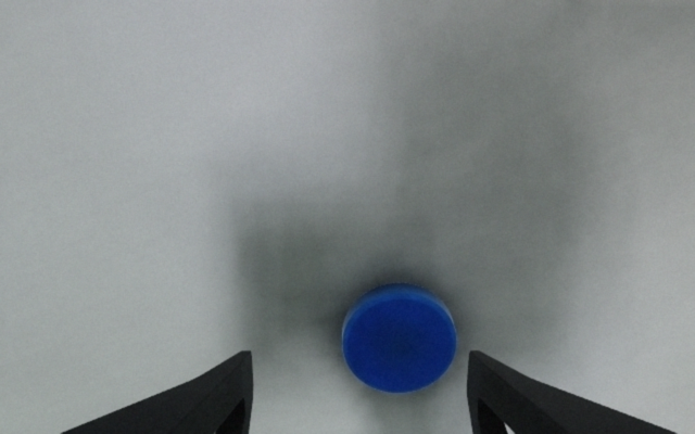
depth difference (the surface at (547, 284) farther than the surface at (438, 29)) ... 0.027 m.
camera-to-blue valve cap at pixel (401, 317) distance ... 0.199 m.
the surface at (51, 107) observed depth ... 0.186 m.
the surface at (420, 62) camera depth ... 0.181 m.
